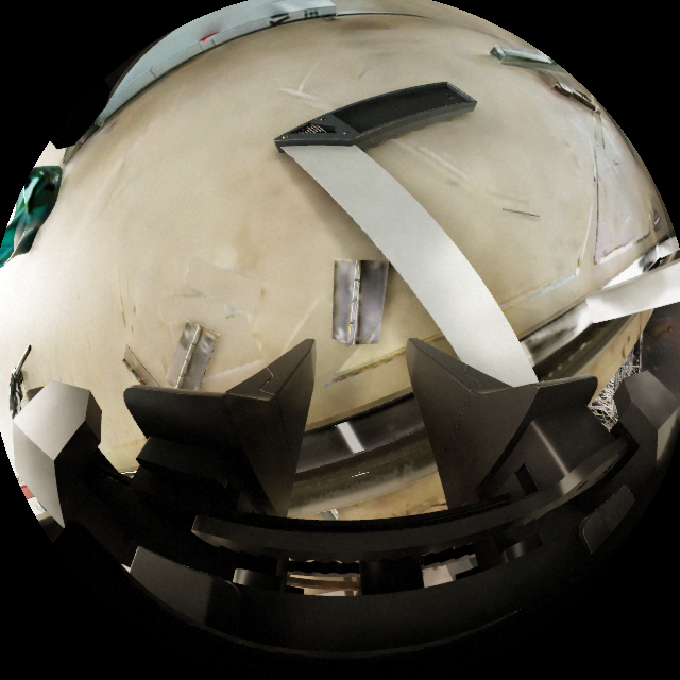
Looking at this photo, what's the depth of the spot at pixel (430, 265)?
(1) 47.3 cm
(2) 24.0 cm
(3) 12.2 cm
(3) 12.2 cm
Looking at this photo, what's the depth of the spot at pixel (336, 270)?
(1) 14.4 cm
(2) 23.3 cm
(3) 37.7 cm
(1) 14.4 cm
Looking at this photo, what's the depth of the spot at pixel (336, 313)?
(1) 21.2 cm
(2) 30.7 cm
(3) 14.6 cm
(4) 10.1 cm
(3) 14.6 cm
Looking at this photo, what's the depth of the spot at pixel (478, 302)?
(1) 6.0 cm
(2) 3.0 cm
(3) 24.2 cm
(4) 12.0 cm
(4) 12.0 cm
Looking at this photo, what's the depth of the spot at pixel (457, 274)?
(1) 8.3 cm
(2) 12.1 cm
(2) 12.1 cm
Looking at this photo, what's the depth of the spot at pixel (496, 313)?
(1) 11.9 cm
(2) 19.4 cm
(1) 11.9 cm
